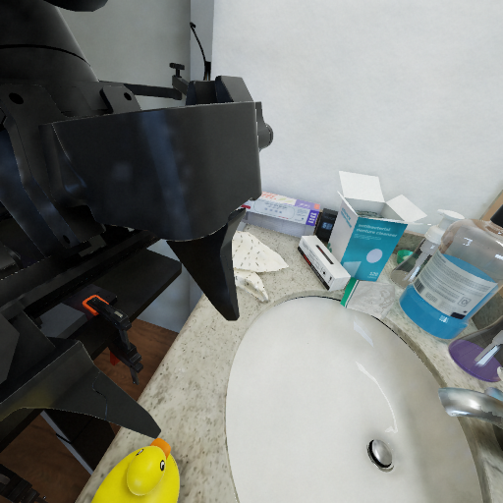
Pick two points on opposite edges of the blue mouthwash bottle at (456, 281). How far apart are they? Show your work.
True size ≈ 21.9 cm
Endpoints: (423, 330), (497, 225)
Apparent size = √((497 − 423)² + (330 − 225)²) = 128 px
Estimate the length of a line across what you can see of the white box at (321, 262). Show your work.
True size ≈ 5.9 cm
Endpoints: (312, 271), (332, 254)
Apparent size = √((332 − 312)² + (271 − 254)²) = 26 px
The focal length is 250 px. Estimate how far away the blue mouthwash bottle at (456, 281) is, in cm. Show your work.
Distance = focal length × true size ÷ apparent size = 250 × 21.9 ÷ 128 = 42.8 cm
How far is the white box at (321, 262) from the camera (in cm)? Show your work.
Distance = focal length × true size ÷ apparent size = 250 × 5.9 ÷ 26 = 56.7 cm
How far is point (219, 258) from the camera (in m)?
0.159
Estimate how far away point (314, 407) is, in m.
0.458
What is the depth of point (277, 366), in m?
0.494
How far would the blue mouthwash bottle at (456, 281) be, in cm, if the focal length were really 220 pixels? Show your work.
Distance = focal length × true size ÷ apparent size = 220 × 21.9 ÷ 128 = 37.6 cm
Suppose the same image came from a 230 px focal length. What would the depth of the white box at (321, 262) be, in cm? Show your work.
Distance = focal length × true size ÷ apparent size = 230 × 5.9 ÷ 26 = 52.2 cm
